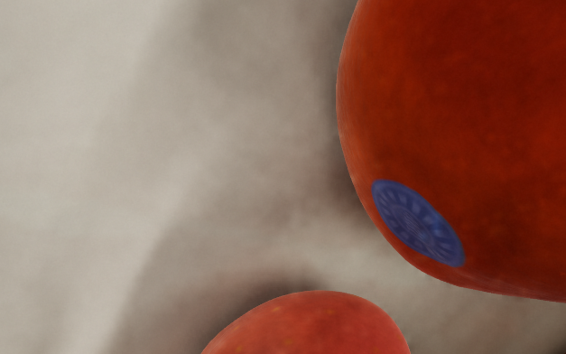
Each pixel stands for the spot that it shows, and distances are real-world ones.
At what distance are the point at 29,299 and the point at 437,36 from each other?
9.3 cm

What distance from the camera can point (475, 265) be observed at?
0.465 ft

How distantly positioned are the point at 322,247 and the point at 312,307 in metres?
0.025

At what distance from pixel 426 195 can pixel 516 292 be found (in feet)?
0.086

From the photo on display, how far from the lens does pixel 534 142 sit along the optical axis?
120mm

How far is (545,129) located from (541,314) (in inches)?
4.53

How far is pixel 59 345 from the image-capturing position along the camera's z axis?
0.172 meters

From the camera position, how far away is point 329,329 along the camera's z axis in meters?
0.161

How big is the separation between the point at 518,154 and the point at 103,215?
80mm

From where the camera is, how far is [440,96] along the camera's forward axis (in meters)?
0.127

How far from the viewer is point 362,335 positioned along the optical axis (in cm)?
16.3

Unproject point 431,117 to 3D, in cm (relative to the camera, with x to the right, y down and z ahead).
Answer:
(2.1, -0.8, 12.9)

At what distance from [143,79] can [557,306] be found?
124 mm

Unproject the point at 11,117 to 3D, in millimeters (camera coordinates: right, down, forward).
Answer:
(-49, -11, 152)

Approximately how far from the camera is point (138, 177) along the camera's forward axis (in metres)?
0.166

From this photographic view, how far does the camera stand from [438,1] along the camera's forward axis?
0.127m

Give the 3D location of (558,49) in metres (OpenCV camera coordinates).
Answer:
(0.035, -0.016, 0.116)

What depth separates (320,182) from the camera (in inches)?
7.19
